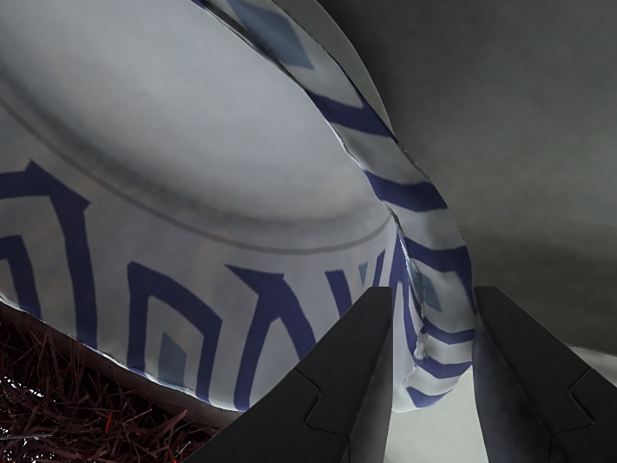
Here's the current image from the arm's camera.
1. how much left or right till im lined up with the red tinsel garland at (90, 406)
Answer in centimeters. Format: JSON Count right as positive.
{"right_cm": -12.3}
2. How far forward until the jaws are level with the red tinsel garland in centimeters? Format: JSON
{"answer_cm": 13.3}
